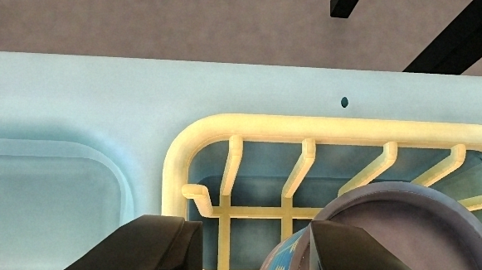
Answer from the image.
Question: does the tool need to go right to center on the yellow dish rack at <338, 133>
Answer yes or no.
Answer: Yes.

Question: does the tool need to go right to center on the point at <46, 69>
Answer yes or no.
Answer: No.

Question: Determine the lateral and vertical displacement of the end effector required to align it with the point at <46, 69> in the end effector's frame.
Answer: Shift 2.9 in to the left and 1.5 in up.

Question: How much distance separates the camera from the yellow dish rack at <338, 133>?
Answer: The depth is 7.9 in.

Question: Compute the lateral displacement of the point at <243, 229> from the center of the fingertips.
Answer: Maybe 0.3 in to the left.

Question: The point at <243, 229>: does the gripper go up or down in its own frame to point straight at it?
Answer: For pointing at the point at <243, 229>, the required vertical shift in the end effector's frame is down.

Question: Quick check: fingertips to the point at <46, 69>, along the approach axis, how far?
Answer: 2.9 in along the approach axis.

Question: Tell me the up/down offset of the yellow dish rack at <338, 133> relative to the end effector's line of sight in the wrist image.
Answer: Moving 0.6 in up aligns it.

